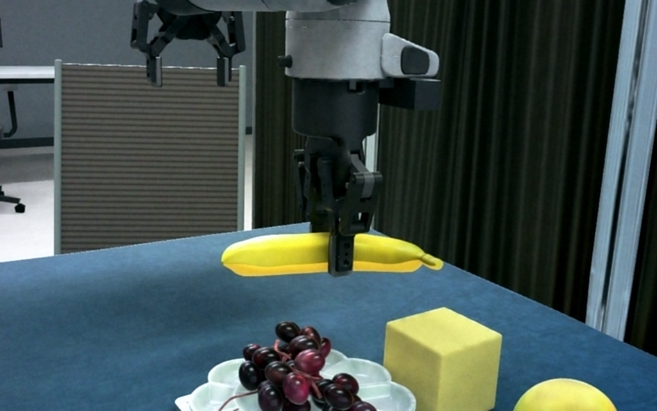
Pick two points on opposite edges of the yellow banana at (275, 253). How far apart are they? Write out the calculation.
Actual size ≈ 3.5 cm
Endpoints: (275, 235), (277, 274)
Size in the image = sqrt((277 - 275)^2 + (274 - 235)^2) = 39 px
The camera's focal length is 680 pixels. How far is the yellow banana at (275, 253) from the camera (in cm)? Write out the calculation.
Depth = focal length * actual size / size in the image = 680 * 3.5 / 39 = 61.0 cm
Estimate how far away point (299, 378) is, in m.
0.49
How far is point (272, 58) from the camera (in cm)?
158.1
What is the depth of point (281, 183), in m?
1.59
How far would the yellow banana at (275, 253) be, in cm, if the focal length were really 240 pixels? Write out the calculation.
Depth = focal length * actual size / size in the image = 240 * 3.5 / 39 = 21.5 cm
